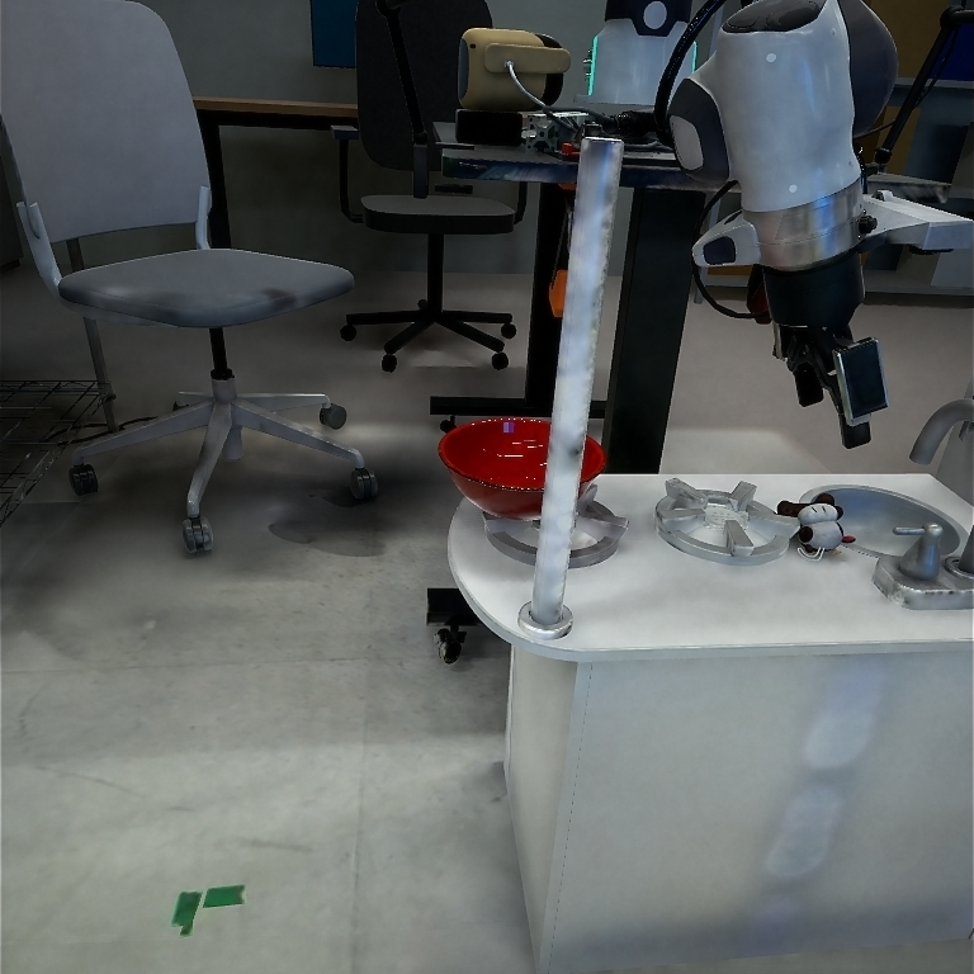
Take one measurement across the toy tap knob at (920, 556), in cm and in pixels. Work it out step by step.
Real size ≈ 4.8 cm
Endpoints: (917, 527), (923, 580)
Size in the image = √((923 - 917)² + (580 - 527)²) = 53 px
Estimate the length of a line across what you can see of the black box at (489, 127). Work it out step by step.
Real size ≈ 9.4 cm
Endpoints: (455, 126), (522, 129)
Size in the image = √((522 - 455)² + (129 - 126)²) = 67 px
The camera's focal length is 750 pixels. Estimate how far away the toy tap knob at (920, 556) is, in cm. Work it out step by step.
Distance = focal length · real size / size in the image = 750 · 4.8 / 53 = 67.9 cm
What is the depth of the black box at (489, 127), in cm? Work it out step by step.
Distance = focal length · real size / size in the image = 750 · 9.4 / 67 = 105.2 cm
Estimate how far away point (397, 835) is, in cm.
92.2
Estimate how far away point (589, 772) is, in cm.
64.9
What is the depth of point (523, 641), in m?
0.589
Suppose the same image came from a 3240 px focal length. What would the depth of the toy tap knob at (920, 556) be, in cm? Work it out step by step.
Distance = focal length · real size / size in the image = 3240 · 4.8 / 53 = 293.4 cm
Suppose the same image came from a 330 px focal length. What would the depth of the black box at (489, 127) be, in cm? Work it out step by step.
Distance = focal length · real size / size in the image = 330 · 9.4 / 67 = 46.3 cm
